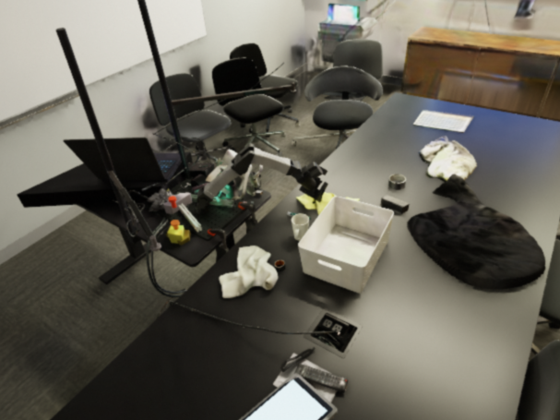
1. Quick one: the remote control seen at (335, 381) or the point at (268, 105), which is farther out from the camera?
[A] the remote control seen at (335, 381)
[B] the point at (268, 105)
B
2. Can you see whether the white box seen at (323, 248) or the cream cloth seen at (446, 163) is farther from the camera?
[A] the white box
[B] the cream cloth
B
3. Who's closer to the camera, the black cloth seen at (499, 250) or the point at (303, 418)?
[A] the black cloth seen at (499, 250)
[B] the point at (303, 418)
B
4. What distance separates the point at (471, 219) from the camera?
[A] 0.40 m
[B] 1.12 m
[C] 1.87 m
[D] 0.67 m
C
